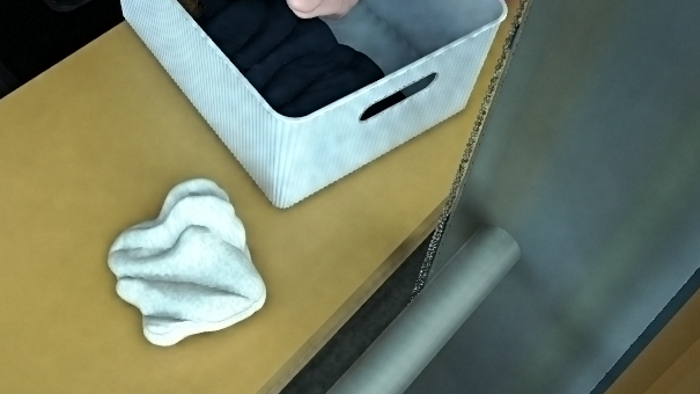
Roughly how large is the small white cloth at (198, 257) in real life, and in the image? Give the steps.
True span: about 13.0 cm
Opposite edges: (120, 296), (245, 234)
Span in the image = sqrt((245 - 120)^2 + (296 - 234)^2) = 140 px
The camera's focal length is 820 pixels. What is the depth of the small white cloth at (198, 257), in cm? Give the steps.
Distance = focal length * true span / span in the image = 820 * 13.0 / 140 = 76.1 cm
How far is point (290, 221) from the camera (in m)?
0.85
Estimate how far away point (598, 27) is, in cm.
47.2
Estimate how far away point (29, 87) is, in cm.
95.6
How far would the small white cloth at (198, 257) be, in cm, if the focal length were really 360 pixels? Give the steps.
Distance = focal length * true span / span in the image = 360 * 13.0 / 140 = 33.4 cm
